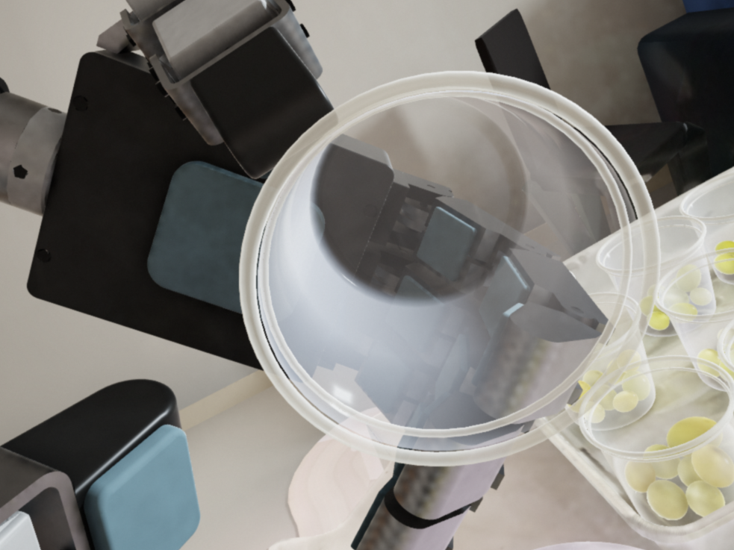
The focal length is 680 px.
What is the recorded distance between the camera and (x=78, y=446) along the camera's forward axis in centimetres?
9.9

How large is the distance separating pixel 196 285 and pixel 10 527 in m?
0.189

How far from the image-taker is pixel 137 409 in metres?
0.106

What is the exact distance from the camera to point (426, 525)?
0.185 m

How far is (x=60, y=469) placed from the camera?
0.094m

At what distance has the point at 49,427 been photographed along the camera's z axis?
103mm

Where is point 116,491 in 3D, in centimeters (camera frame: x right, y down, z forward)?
(-3.5, 3.0, 9.4)

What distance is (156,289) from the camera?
273 millimetres

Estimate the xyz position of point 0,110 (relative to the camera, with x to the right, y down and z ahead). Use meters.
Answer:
(-0.135, -0.061, 0.251)

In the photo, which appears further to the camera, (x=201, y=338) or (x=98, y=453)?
(x=201, y=338)

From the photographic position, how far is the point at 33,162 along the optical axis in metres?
0.250

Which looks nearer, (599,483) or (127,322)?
(127,322)

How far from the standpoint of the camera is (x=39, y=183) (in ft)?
0.827

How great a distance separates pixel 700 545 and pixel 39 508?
0.983 ft

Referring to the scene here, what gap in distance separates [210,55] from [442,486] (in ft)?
0.396

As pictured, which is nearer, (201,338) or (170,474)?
(170,474)

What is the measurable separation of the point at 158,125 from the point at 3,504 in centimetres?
19.1
